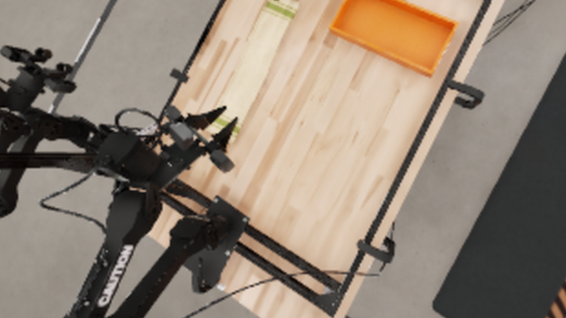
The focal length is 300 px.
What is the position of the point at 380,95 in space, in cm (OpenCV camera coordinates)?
(27.1, -17.2, 76.7)

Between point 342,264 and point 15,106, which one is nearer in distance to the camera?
point 342,264

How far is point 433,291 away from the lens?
1466 millimetres

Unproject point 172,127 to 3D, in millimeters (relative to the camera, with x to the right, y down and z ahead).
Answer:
(-196, -64, 598)

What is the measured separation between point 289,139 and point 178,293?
1.543m

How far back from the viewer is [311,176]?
2.769 feet

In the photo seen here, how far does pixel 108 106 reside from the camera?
226.0 centimetres

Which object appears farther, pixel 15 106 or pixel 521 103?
pixel 521 103

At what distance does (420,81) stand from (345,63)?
0.709ft

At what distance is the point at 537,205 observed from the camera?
1260 millimetres

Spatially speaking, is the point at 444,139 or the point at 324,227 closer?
the point at 324,227

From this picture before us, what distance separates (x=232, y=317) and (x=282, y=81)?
1514 millimetres

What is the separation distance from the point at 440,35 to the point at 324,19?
0.339 m

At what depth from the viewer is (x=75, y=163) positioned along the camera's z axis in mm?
832

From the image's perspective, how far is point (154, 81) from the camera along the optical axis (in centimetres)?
212.6

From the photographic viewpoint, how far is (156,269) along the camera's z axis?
2.369ft

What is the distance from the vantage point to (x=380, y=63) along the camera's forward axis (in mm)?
766
